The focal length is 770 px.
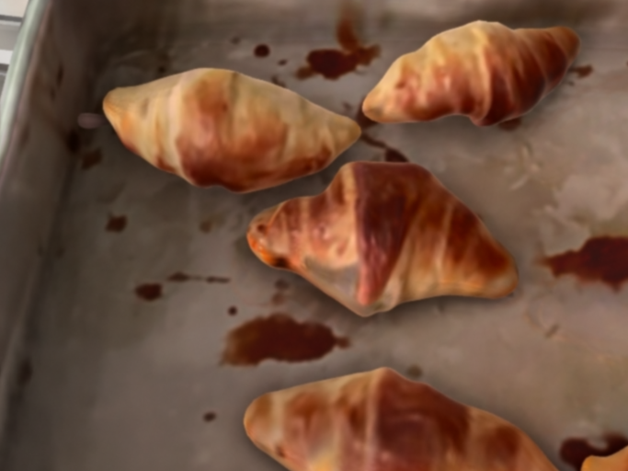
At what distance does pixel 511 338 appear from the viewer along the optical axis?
259mm

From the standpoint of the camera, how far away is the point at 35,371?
27.1cm

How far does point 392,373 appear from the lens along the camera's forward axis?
240 mm

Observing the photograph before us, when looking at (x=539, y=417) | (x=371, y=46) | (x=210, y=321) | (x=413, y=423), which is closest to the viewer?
(x=413, y=423)

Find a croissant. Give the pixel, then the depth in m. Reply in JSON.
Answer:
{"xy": [254, 119], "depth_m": 0.255}

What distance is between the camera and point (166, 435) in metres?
0.257

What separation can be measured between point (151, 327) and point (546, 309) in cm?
13.6

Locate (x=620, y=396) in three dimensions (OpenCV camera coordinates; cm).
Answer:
(9.7, 5.1, 24.8)

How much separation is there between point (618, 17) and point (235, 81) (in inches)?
5.83

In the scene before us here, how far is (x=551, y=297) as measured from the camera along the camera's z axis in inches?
10.35

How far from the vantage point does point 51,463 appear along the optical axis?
0.844ft

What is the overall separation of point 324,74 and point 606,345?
5.75 inches

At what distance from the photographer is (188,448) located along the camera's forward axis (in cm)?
25.5

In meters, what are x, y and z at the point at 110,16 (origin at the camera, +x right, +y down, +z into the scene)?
(-0.083, -0.089, 0.313)

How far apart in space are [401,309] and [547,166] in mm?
76

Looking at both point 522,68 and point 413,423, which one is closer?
point 413,423

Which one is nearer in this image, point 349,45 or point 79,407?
point 79,407

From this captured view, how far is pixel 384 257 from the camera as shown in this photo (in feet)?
0.793
